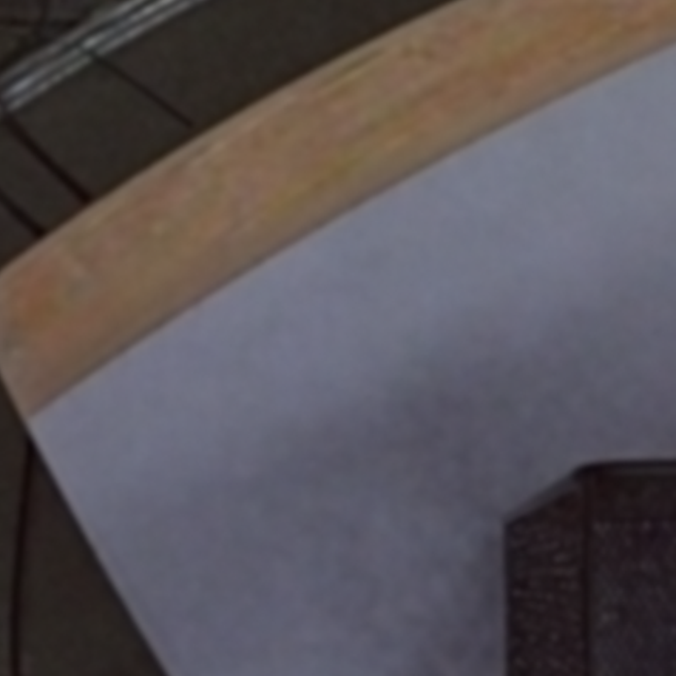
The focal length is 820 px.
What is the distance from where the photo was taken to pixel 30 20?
1153 mm

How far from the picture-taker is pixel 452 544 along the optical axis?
11.64 inches

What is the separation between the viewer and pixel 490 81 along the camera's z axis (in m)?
0.38

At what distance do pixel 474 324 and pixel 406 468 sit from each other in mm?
63

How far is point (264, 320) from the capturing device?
32.7cm

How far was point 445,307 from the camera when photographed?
32.2 cm

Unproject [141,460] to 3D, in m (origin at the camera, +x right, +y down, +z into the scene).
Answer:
(-0.078, 0.046, 0.315)

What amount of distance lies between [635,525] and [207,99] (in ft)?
3.03

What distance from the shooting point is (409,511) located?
30.0 cm

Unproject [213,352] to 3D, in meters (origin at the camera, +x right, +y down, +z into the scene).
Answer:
(-0.049, 0.005, 0.325)

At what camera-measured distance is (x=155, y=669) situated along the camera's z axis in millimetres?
872

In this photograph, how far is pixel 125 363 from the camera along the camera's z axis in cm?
32.7

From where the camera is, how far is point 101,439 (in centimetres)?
31.9

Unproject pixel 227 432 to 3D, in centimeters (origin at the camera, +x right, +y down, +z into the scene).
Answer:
(-4.3, 3.6, 31.5)
